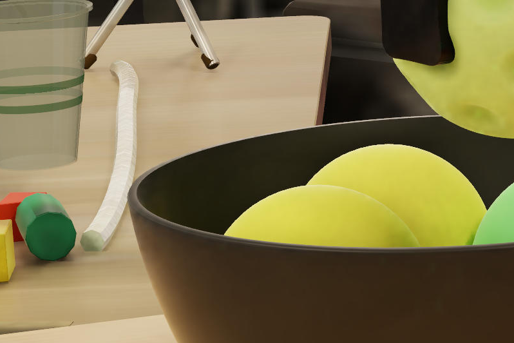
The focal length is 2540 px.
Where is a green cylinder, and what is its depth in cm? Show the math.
Pixel: (38, 216)
Endpoints: (23, 238), (68, 215)
Span in pixels = √((68 - 23)² + (238 - 215)²) = 51 px
Actual span ≈ 3.2 cm
Distance from the camera = focal length × actual span / span in pixels = 2540 × 3.2 / 51 = 159.4 cm
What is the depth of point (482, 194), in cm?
76.2
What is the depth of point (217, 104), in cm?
206.5
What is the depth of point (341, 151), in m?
0.760
